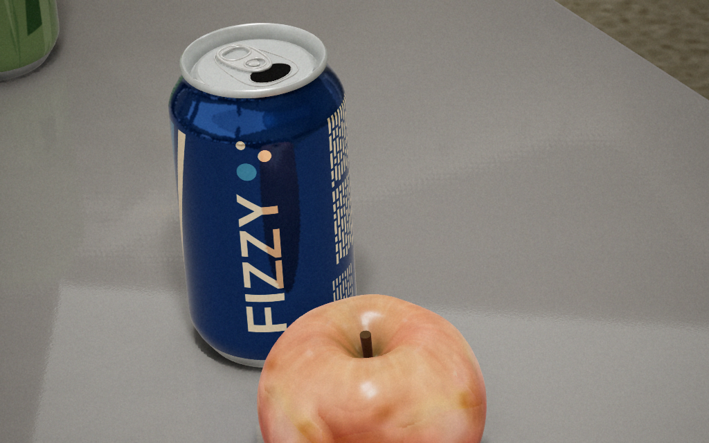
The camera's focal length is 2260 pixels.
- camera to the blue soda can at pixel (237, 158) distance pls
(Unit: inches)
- 32.0 in
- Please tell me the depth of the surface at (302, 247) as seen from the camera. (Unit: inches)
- 33.0 in
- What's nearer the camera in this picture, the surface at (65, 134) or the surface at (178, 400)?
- the surface at (178, 400)
